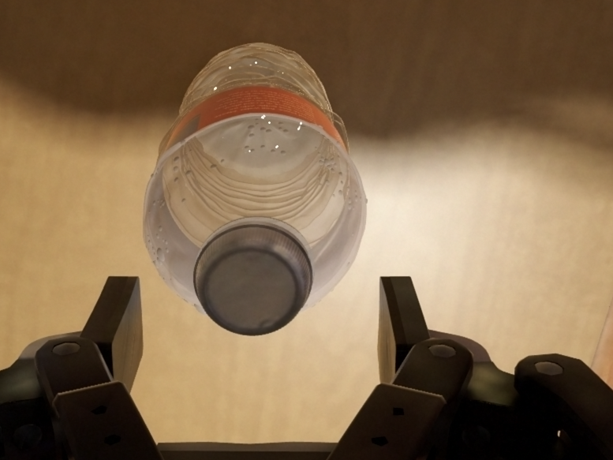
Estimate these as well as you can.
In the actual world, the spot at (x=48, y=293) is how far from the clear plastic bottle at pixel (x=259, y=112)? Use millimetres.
approximately 220 mm
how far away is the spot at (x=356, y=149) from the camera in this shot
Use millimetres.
approximately 406 mm
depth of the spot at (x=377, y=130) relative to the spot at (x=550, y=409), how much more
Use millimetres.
approximately 253 mm
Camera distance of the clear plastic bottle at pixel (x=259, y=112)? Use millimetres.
approximately 249 mm
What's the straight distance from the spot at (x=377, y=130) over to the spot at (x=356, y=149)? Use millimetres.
approximately 13 mm
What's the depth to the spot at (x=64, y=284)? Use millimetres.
approximately 423 mm
